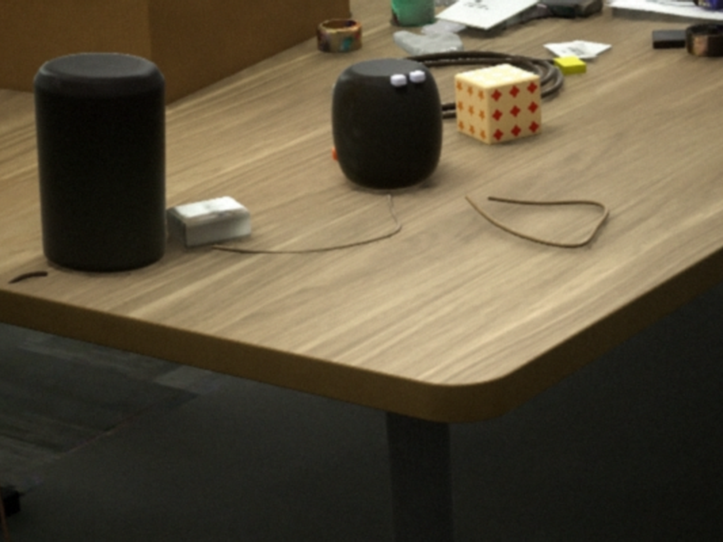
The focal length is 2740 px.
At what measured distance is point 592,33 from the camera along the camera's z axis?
110.78 inches

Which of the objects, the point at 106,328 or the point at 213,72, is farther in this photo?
the point at 213,72

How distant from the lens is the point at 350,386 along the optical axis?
1982mm

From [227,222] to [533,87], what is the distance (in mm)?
368

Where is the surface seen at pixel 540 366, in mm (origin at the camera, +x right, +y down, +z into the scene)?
(129, 69, 1978)

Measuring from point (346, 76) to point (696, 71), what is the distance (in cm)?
46.6

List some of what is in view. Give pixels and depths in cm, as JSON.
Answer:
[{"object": "patterned cube", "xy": [482, 95], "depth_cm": 245.0}, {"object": "coiled brown cable", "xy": [505, 58], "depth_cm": 270.9}, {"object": "black portable speaker", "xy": [379, 110], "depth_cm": 231.6}, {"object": "white tag", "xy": [585, 52], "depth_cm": 272.5}, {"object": "power adaptor", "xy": [189, 226], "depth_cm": 222.9}]

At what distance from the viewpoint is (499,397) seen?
1.94 metres

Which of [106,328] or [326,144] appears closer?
[106,328]

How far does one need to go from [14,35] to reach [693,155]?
71.3 centimetres

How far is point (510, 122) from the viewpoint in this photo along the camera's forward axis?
2463 mm

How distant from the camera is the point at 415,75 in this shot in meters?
2.32

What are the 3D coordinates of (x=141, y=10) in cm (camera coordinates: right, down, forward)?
(-20.9, -24.8, 260.1)

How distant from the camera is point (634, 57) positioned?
2717 mm

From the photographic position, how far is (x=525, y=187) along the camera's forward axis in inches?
92.29

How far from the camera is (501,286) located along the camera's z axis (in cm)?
211.6

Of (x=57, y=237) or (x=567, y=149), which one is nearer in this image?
(x=57, y=237)

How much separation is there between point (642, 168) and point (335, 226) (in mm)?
289
